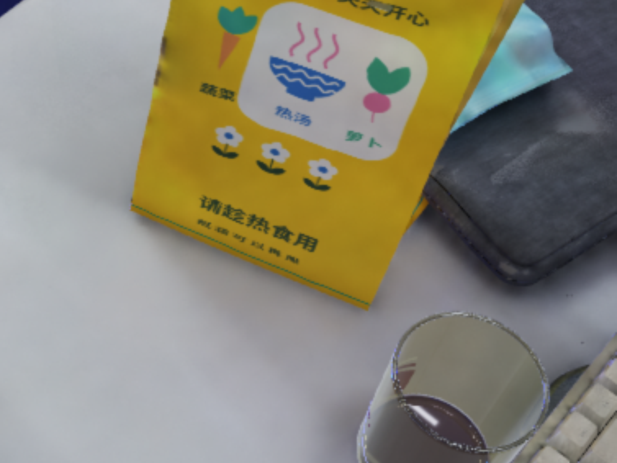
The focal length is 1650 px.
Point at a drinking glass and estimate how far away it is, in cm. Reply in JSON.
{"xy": [426, 406], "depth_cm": 89.9}
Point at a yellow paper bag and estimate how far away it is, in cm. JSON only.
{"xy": [367, 40], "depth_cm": 79.9}
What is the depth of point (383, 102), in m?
0.821
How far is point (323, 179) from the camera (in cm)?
87.6
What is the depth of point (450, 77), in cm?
79.8
